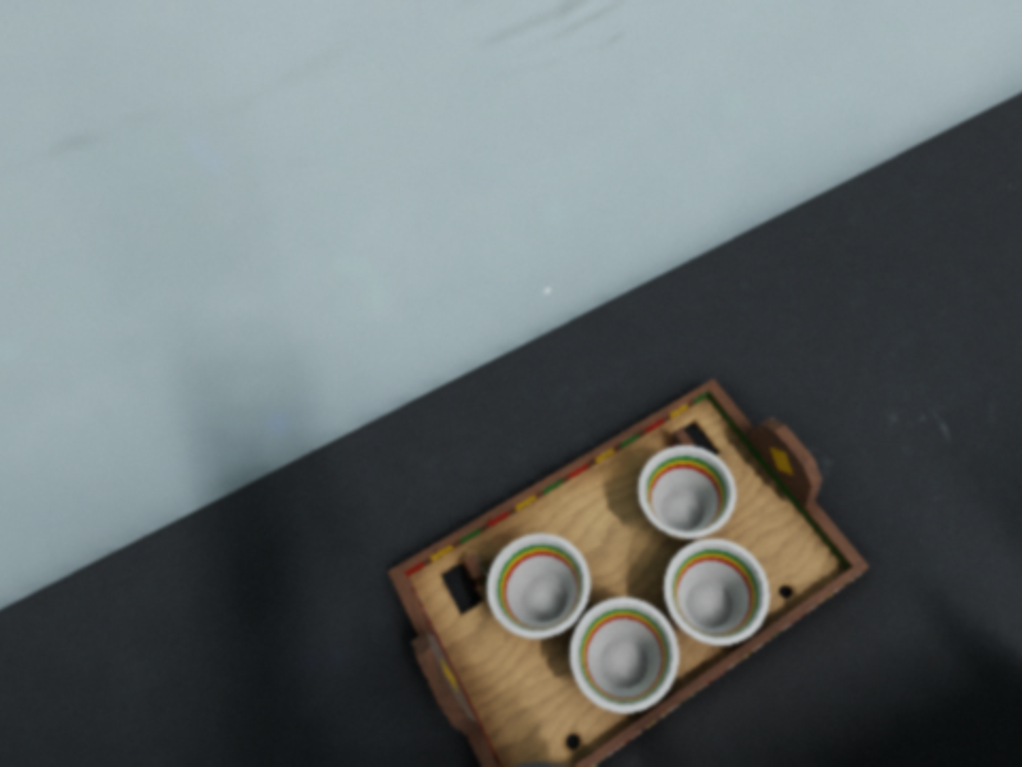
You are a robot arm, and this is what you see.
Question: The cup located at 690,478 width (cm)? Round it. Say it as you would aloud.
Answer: Four centimetres

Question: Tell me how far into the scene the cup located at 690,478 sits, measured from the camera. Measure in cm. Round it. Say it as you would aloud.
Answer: Thirty-one centimetres

